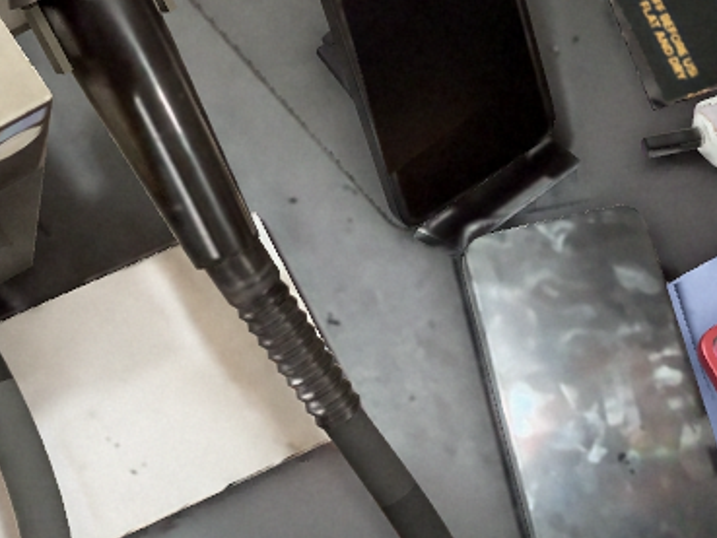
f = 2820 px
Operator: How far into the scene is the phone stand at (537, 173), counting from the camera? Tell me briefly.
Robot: About 1047 mm.
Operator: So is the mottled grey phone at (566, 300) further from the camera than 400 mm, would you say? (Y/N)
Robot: Y
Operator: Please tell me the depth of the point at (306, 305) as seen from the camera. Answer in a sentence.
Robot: The point at (306, 305) sits about 1027 mm away.
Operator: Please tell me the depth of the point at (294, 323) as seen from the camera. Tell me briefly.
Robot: Roughly 916 mm.
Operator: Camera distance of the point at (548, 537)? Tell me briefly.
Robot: Looks like 997 mm.
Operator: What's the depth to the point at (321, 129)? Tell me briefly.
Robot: 1051 mm from the camera.
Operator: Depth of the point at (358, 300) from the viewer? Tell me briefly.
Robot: 1031 mm, roughly.
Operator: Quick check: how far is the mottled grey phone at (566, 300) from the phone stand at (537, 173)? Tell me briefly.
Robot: Around 51 mm.
